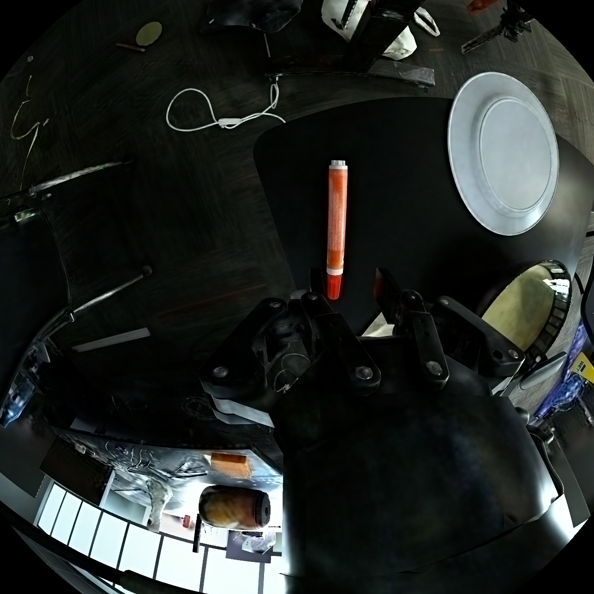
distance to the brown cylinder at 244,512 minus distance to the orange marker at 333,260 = 56.5 centimeters
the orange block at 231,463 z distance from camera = 73.7 centimeters
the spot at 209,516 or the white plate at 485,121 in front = the white plate at 485,121
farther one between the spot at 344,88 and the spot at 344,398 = the spot at 344,88
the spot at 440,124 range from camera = 17.0 centimeters
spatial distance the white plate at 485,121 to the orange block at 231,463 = 104.1 centimeters
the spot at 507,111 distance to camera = 13.9 centimeters
